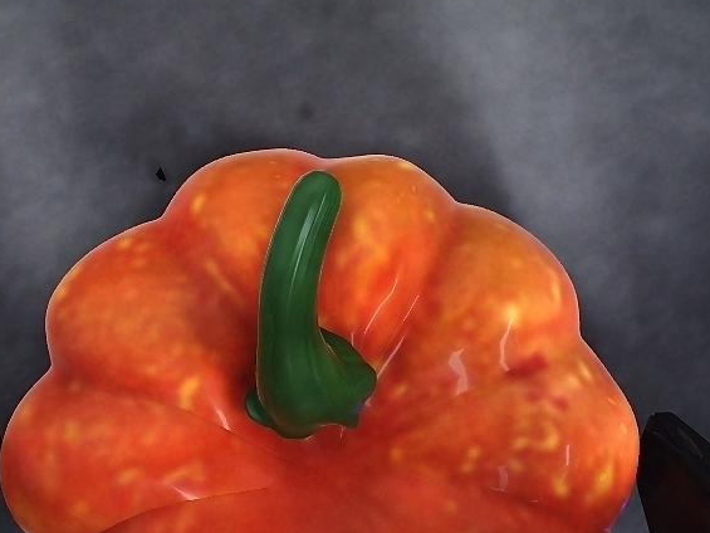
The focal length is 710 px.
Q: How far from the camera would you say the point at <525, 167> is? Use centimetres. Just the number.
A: 12.8
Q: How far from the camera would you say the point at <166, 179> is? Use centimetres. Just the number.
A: 12.7
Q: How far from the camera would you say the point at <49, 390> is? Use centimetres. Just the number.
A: 8.1
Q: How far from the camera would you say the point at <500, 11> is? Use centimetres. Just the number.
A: 12.8
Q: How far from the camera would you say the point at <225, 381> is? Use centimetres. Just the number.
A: 7.6
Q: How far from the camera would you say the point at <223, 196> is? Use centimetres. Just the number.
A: 8.0
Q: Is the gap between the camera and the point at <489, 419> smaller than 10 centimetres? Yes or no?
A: Yes
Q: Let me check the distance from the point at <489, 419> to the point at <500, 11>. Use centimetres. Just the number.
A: 8.2
